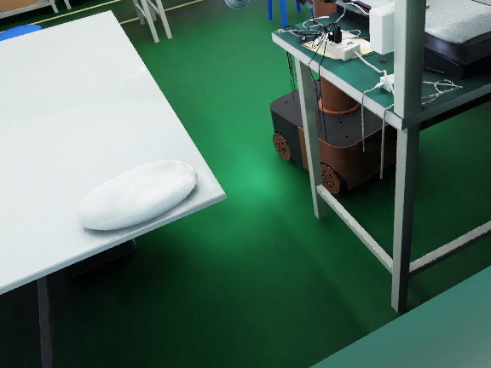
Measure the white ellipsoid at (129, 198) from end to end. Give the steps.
Real size ≈ 22.0 cm
Edges: (81, 223), (193, 167)
Size in pixels = √((193 - 81)² + (223 - 167)²) = 125 px
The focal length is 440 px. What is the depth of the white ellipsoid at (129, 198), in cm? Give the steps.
Depth = focal length × real size / size in pixels = 440 × 22.0 / 125 = 77.4 cm
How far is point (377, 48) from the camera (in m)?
0.855
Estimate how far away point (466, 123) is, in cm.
213.4
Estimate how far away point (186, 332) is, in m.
1.465
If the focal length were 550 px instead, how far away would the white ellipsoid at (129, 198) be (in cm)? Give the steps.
Depth = focal length × real size / size in pixels = 550 × 22.0 / 125 = 96.8 cm
